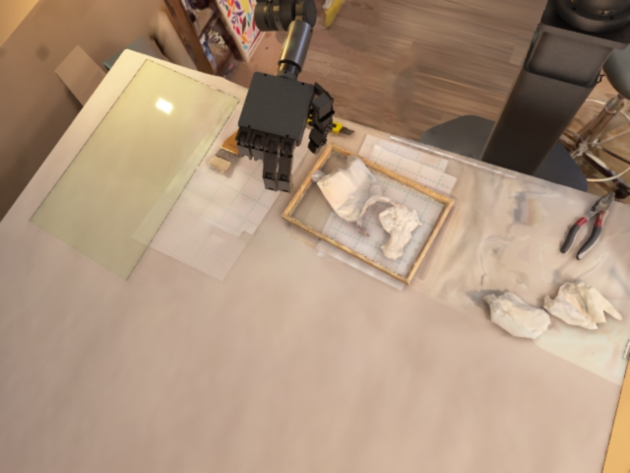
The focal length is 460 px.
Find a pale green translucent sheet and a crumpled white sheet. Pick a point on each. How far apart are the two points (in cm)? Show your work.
Pale green translucent sheet: pixel (115, 169), depth ≈ 113.0 cm
Crumpled white sheet: pixel (347, 180), depth ≈ 101.7 cm
Difference across the image ≈ 56.0 cm
Depth difference = 113.0 - 101.7 = 11.3 cm
Total distance = sqrt(difference across the image^2 + depth difference^2) = sqrt(56.0^2 + 11.3^2) = 57.1 cm
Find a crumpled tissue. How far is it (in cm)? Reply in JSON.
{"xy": [400, 215], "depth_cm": 99.1}
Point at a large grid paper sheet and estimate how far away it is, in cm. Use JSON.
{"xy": [226, 210], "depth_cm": 106.3}
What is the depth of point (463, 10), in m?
2.362
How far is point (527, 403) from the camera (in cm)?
85.5
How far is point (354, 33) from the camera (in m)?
2.378
